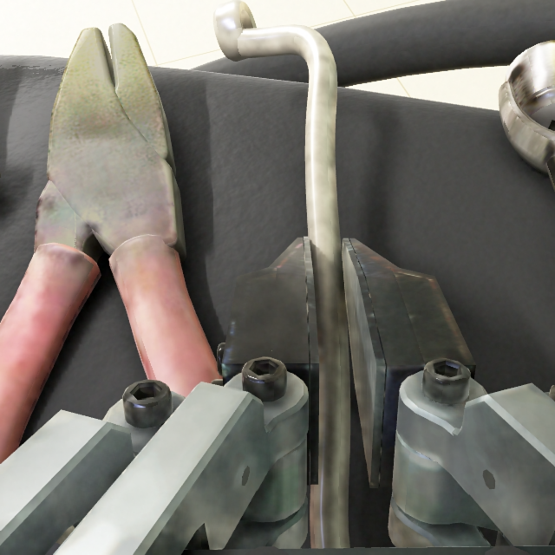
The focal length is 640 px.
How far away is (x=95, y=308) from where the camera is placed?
15.5cm

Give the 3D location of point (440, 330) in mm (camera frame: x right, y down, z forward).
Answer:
(22, 7, 87)

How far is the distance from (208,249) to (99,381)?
4.3 centimetres

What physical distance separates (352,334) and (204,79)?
131mm

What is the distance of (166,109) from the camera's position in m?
0.197

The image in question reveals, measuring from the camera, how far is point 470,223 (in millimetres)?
166

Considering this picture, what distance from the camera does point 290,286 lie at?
0.100m

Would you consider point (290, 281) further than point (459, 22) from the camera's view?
No

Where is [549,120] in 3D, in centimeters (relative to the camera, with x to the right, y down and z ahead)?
(7.4, -4.3, 17.3)

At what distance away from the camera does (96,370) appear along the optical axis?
14.6 cm

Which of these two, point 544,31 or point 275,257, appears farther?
point 544,31

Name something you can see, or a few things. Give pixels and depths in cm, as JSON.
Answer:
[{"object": "red-handled pliers", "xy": [129, 143], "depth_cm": 16.3}]

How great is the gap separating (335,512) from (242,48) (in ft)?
0.384

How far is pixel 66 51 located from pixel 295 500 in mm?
1629

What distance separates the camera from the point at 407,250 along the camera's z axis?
6.37 inches

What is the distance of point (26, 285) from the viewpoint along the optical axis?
5.74 inches

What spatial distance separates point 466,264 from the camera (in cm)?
15.9

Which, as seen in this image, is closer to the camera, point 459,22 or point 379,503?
point 379,503
